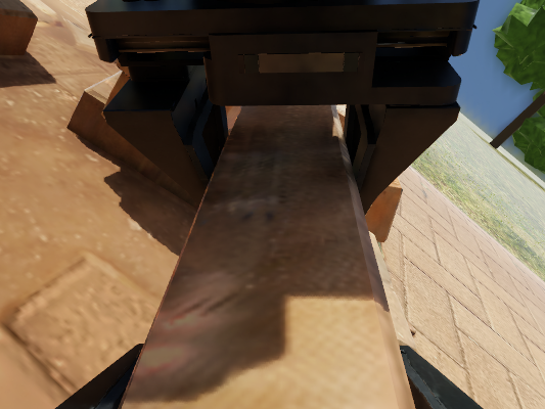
camera to pixel (306,181) distance pls
(in centimetres) Leave out the unit.
=> 13.7
Now find how far pixel (407,105) is from pixel (398,90). (in centimetres) Leave out the unit.
=> 0.6
how far away is pixel (428,16) from the camera in this shot
(in centimetres) Leave out the unit.
=> 10.3
Which is farther from the spot the photo was taken from, pixel (407,105) or pixel (125,160)?
=> pixel (125,160)
Tell me how far into the scene pixel (297,101) sits, measured from the camera. (in centimetres) Leave out the unit.
=> 11.7
